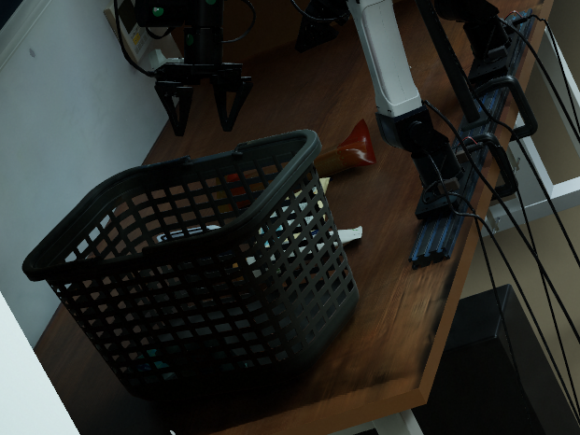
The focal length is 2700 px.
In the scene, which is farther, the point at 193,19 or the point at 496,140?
the point at 496,140

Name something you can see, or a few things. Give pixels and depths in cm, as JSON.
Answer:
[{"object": "dark grey plastic basket", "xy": [309, 315], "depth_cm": 385.2}]

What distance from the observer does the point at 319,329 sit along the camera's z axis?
3.93m

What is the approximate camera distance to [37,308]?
4.52 metres

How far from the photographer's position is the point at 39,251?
3.99 metres

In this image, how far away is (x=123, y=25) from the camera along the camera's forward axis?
16.829ft

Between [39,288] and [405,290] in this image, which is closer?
[405,290]

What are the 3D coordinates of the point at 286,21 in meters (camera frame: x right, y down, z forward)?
(-0.007, -0.386, 5.298)

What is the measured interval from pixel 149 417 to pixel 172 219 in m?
0.77

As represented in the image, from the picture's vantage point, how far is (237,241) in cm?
374.8

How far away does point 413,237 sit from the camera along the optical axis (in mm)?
4151

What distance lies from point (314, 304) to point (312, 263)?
0.06 m

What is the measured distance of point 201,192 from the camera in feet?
13.36

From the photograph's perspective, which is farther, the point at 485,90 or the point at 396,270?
the point at 485,90

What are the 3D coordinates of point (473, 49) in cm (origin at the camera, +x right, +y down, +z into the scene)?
(31.3, -28.7, 460.1)

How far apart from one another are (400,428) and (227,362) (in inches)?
11.05

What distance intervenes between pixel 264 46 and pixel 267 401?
159.6 centimetres

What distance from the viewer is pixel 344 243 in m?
4.20
